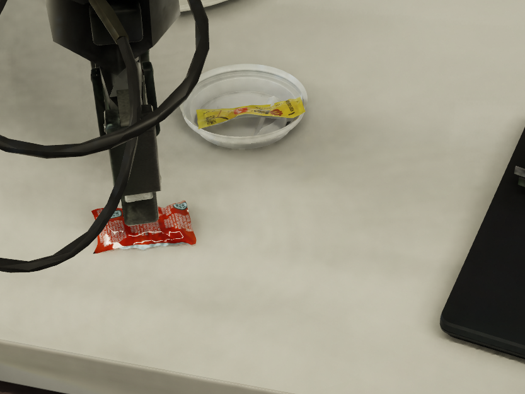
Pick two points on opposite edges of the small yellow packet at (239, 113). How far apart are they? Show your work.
Real size ≈ 7.6 cm
Edge pixels: (197, 119), (303, 106)
Size in the image = √((303 − 197)² + (119 − 106)²) = 107 px
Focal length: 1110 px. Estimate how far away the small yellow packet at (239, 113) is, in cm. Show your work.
Depth = focal length × real size / size in the image = 1110 × 7.6 / 107 = 78.8 cm
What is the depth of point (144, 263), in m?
0.71
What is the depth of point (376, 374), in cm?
63.0
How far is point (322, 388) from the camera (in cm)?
62.4
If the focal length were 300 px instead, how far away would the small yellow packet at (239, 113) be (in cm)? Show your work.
Depth = focal length × real size / size in the image = 300 × 7.6 / 107 = 21.3 cm
